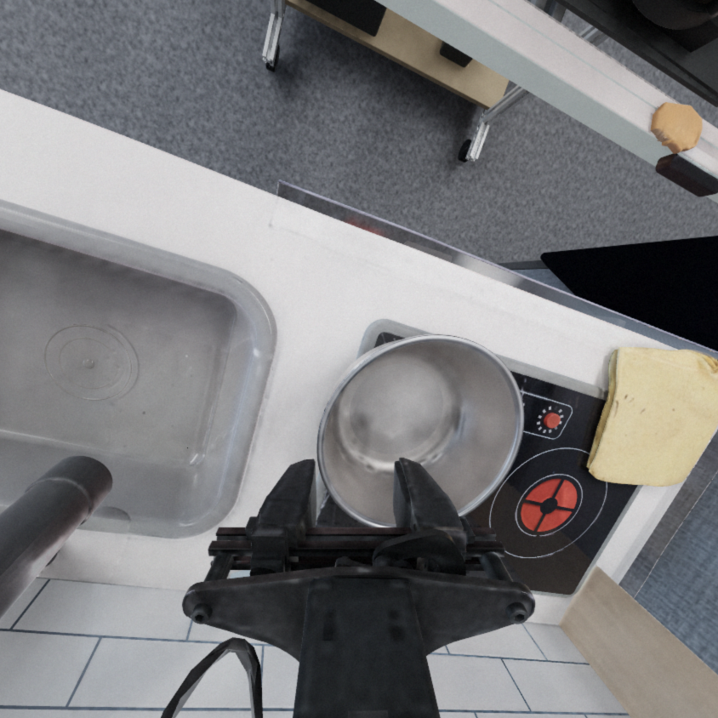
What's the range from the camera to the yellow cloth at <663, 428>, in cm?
27.2cm
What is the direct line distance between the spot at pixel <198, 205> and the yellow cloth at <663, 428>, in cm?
36.1cm
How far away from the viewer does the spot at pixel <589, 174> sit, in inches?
36.2in
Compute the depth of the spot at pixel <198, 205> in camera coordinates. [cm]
18.4cm
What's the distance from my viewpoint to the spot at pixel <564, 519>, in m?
0.287m
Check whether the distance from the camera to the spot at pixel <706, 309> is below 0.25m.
no
